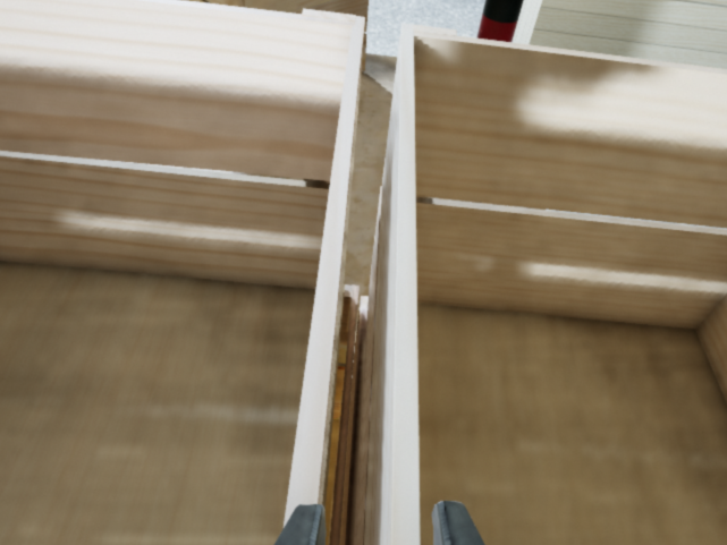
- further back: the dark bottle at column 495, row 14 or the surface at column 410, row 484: dark bottle at column 495, row 14
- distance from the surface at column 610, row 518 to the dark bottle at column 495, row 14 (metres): 1.000
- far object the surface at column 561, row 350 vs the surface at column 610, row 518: surface at column 561, row 350
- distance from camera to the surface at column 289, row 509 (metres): 0.133
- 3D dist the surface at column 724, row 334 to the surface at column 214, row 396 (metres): 0.405
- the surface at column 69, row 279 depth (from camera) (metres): 0.459
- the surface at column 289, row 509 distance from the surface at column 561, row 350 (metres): 0.364
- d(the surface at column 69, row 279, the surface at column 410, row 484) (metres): 0.412
